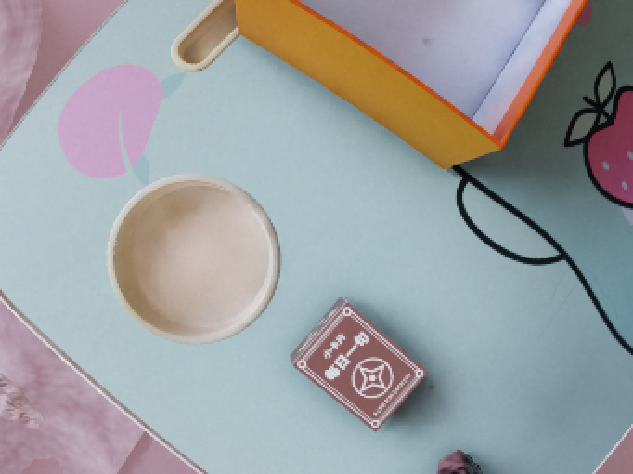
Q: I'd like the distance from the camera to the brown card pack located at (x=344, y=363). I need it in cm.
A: Around 24.5 cm.
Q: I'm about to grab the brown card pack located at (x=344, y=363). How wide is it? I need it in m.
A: The brown card pack located at (x=344, y=363): about 0.039 m.
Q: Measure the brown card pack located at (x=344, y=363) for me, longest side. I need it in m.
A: Looks like 0.057 m.
